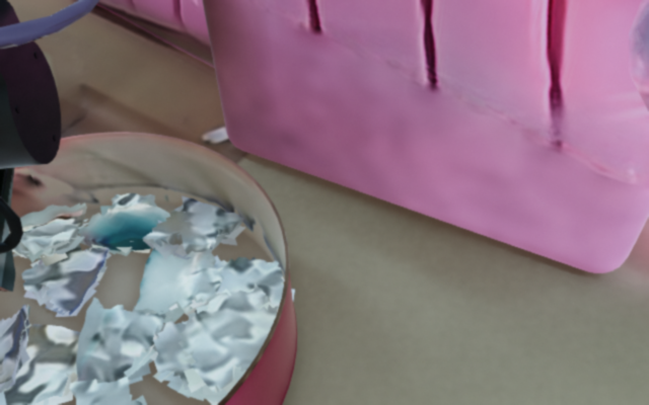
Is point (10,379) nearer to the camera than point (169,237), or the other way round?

Point (10,379)

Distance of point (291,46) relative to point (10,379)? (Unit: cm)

29.3 centimetres

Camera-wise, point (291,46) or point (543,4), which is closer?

Point (543,4)

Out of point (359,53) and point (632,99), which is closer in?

Point (632,99)

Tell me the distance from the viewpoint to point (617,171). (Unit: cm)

40.3 centimetres

